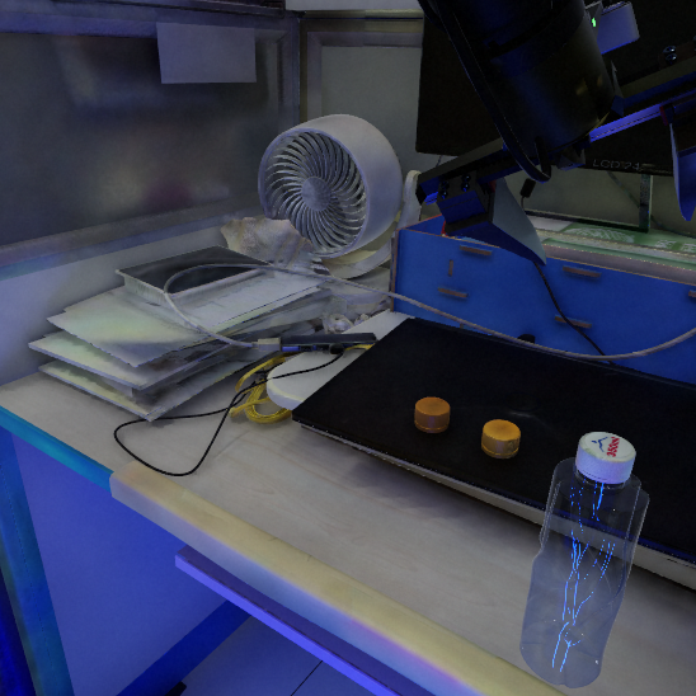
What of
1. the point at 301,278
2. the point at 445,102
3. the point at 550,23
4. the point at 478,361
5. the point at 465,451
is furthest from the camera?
the point at 301,278

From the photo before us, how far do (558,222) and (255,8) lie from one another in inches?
22.05

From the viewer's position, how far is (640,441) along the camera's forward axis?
0.54m

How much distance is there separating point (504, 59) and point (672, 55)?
0.312 feet

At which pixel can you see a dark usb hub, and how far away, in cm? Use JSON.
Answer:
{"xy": [294, 342], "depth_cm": 74.0}

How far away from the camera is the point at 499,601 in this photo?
0.49m

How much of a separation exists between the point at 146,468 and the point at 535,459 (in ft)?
1.23

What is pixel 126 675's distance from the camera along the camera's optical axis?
1.12m

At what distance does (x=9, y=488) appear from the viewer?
0.84 m

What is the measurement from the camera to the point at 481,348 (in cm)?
68.8

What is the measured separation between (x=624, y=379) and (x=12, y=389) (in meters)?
0.71

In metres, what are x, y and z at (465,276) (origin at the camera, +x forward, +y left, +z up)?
(0.790, -0.147, 0.090)

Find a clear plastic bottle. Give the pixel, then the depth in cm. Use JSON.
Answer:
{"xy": [551, 648], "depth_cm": 41.4}

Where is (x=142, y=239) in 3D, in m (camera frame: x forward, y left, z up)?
(0.906, 0.291, 0.154)

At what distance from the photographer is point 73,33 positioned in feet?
2.50

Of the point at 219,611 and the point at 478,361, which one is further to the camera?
the point at 219,611

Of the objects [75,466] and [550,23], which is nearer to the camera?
[550,23]

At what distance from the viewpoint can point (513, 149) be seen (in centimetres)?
28.5

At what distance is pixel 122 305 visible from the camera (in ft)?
2.73
